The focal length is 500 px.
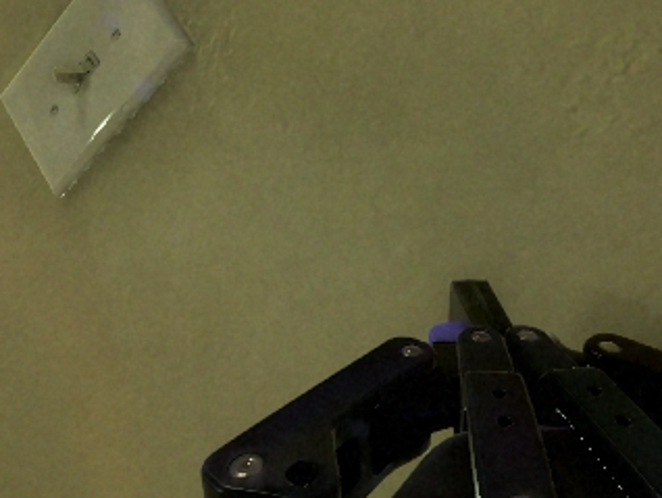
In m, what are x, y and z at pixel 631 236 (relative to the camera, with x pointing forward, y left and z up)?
(0.176, -0.115, 0.005)

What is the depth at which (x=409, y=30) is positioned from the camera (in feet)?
0.718

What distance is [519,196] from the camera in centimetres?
19.6

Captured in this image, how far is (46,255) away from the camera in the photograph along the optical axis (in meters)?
0.324

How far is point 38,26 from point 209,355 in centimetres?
22.9

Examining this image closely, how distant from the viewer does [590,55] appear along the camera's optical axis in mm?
184

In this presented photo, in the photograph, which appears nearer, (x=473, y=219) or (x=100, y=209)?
(x=473, y=219)

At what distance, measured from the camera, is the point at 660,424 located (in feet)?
0.357

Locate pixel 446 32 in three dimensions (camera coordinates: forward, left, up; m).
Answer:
(0.211, -0.051, 0.093)

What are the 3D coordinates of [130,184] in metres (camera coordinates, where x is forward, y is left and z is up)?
(0.294, 0.109, 0.036)

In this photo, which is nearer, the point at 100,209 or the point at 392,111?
the point at 392,111

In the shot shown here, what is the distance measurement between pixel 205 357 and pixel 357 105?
0.150 m

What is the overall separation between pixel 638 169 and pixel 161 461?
0.898ft

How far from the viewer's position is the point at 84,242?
31.0cm

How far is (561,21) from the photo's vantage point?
0.189m

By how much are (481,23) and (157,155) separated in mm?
181

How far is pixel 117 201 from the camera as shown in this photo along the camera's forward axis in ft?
0.978

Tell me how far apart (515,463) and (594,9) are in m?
0.183

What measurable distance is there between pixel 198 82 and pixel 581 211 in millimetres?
201

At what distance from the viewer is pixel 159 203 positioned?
28.4 cm
